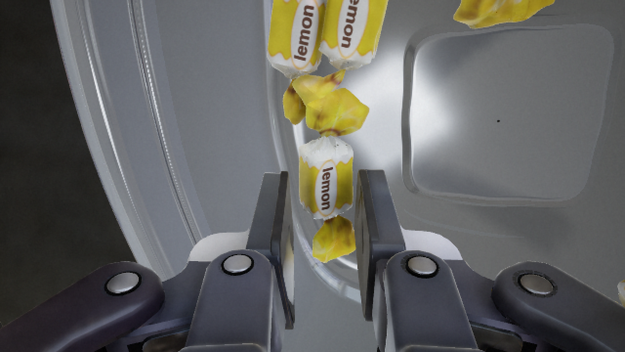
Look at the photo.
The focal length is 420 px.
From where the picture was taken, the surface at x=78, y=196 is about 7.0 inches away.
The depth gap between the sweet @ x=331, y=198 and the farther surface at x=95, y=191 is 2.1 inches.
In the comparison between the surface at x=452, y=281 and the surface at x=84, y=273, the closer to the camera is the surface at x=452, y=281.
With the surface at x=399, y=320 set to zero depth, the surface at x=20, y=148 sits at 4.4 inches.
The surface at x=290, y=94 has a depth from the camera of 4.6 inches.
Between the surface at x=399, y=320 and the sweet @ x=331, y=198, the distance is 2.3 inches.
